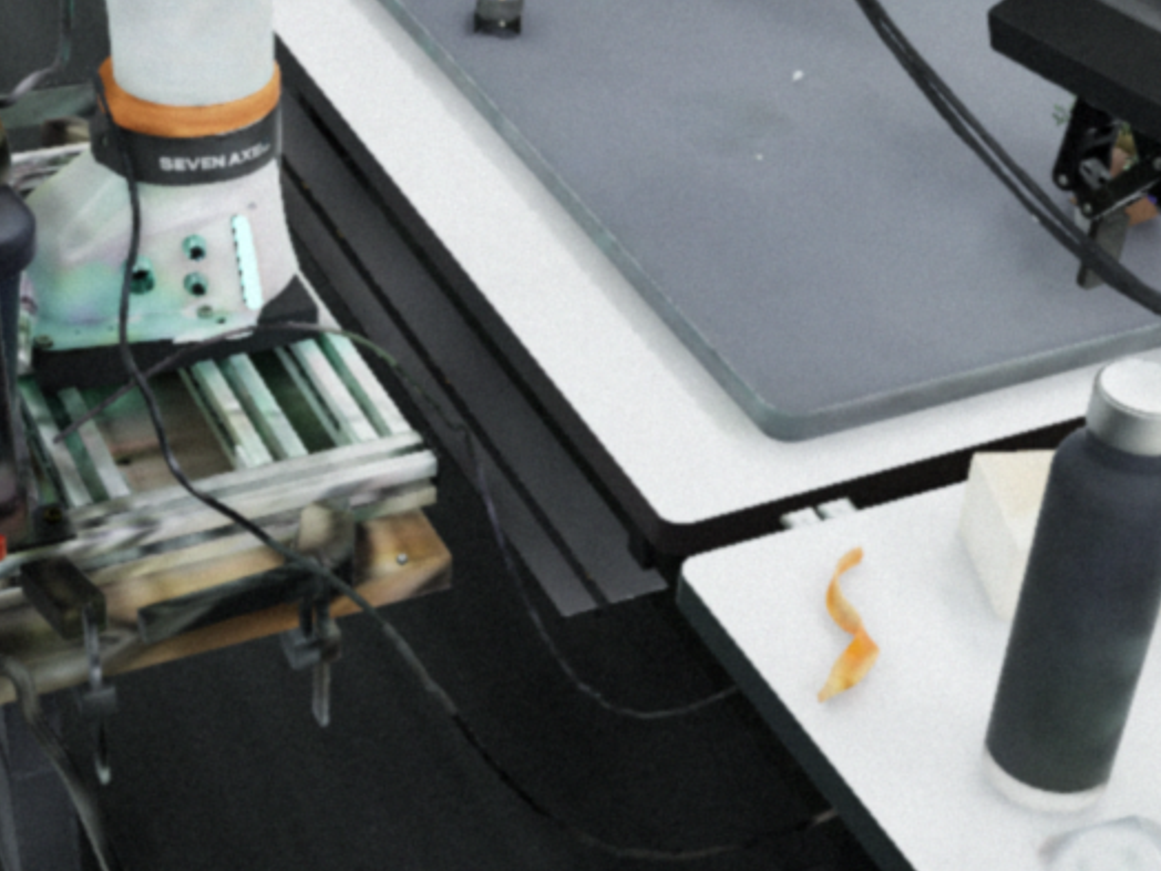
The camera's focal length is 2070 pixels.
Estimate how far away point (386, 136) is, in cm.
171.9
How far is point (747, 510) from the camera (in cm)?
134.9
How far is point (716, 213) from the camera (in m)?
1.631
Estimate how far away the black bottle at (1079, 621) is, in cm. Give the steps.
Physical span ≈ 7.0 cm
Edges: (1017, 606), (1151, 640)
Apparent span = √((1151 − 1017)² + (640 − 606)²) = 138 px
Depth = focal length × physical span / apparent span = 2070 × 7.0 / 138 = 105.0 cm
